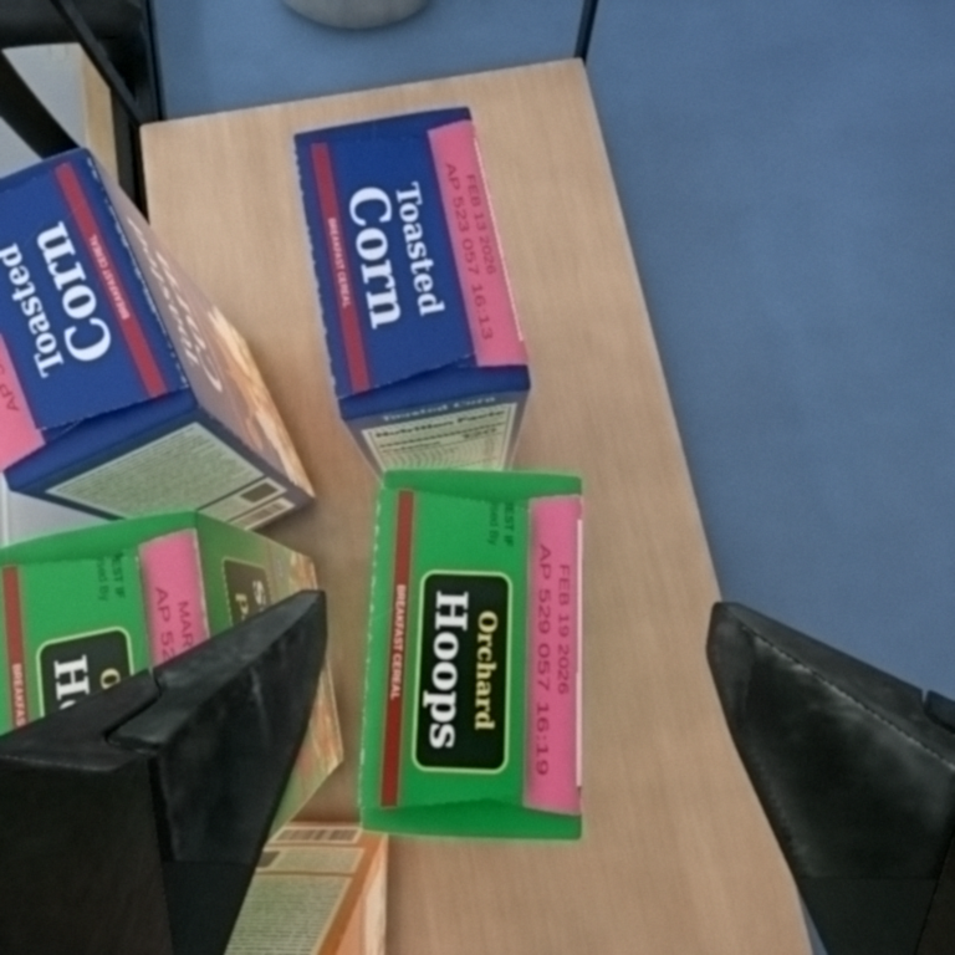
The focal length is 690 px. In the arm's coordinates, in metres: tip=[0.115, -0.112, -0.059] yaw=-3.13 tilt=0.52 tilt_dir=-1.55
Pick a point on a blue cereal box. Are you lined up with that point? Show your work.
Blue cereal box: at (424, 407)
Spot straight below the gripper: (507, 627)
Gap right in the picture ≈ -0.018 m
Gap up in the picture ≈ 0.047 m
Picture right, in the arm's axes = (cos(yaw), sin(yaw)) = (cos(-3.13), sin(-3.13)) = (-1.000, -0.012)
Picture up, in the arm's axes = (-sin(yaw), cos(yaw)) = (0.012, -1.000)
Move = gap right · picture right + gap up · picture up = -0.018 · (-1.000, -0.012) + 0.047 · (0.012, -1.000) = (0.019, -0.047) m
Goal = tip + move = (0.115, -0.112) + (0.019, -0.047) = (0.134, -0.159) m
Distance to move = √(0.019² + (-0.047)²) = 0.051 m
Lined up (within 0.02 m)? 0.051 ≥ 0.02, so no
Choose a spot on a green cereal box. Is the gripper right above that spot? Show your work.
Green cereal box: at (491, 706)
Spot straight below the gripper: (507, 627)
Gap right in the picture ≈ -0.003 m
Gap up in the picture ≈ -0.016 m
Picture right, in the arm's axes = (cos(yaw), sin(yaw)) = (cos(-3.13), sin(-3.13)) = (-1.000, -0.012)
Picture up, in the arm's axes = (-sin(yaw), cos(yaw)) = (0.012, -1.000)
Move = gap right · picture right + gap up · picture up = -0.003 · (-1.000, -0.012) + (-0.016) · (0.012, -1.000) = (0.003, 0.016) m
Goal = tip + move = (0.115, -0.112) + (0.003, 0.016) = (0.118, -0.096) m
Distance to move = √(0.003² + 0.016²) = 0.016 m
Lined up (within 0.02 m)? 0.016 < 0.02, so yes
